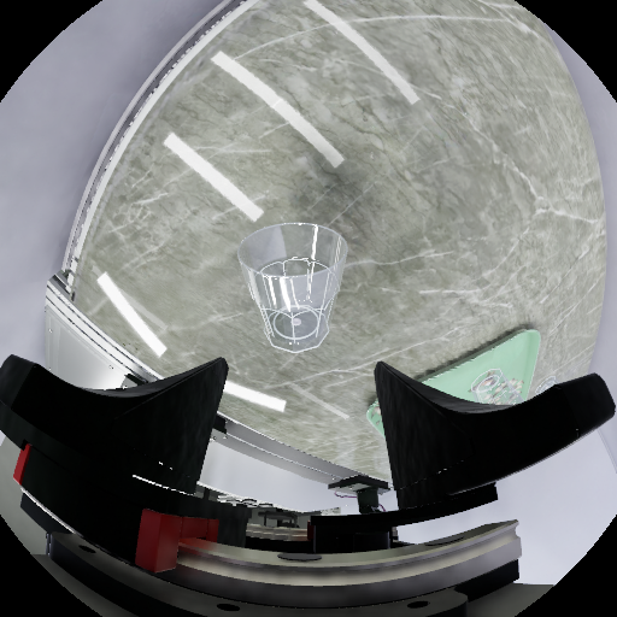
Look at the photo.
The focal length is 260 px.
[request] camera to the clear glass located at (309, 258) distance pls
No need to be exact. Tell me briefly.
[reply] Maybe 23 centimetres.
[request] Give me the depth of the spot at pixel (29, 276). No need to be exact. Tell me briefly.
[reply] Somewhere near 19 centimetres.
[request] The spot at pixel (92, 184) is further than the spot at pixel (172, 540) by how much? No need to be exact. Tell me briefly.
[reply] Close to 19 centimetres.
